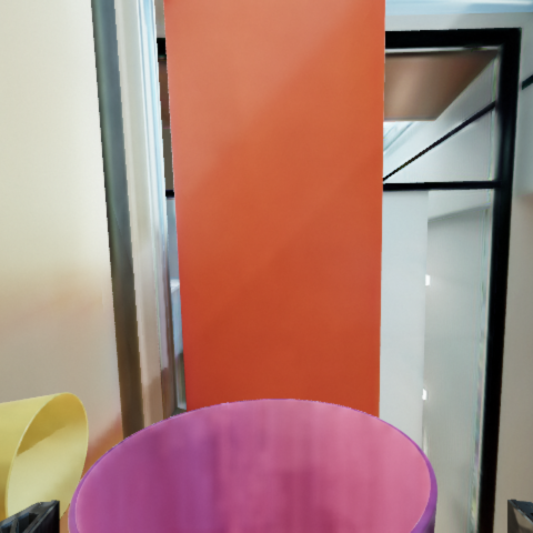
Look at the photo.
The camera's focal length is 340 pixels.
The forward offset of the spot at (202, 416) from the gripper's fingertips along the gripper's pointing direction is 11 mm.
The off-center distance of the spot at (54, 71) from the gripper centerline is 214 mm to the left.
The distance from the fingertips to the spot at (13, 52) is 372 mm.
Aligning the claw with the spot at (202, 416) in the gripper frame takes 24 mm to the left and 15 mm up.
Going by the hand-eye camera, the hand must shift toward the spot at (54, 71) up.
The forward distance from the fingertips along the gripper's axis to the spot at (54, 71) is 249 mm.
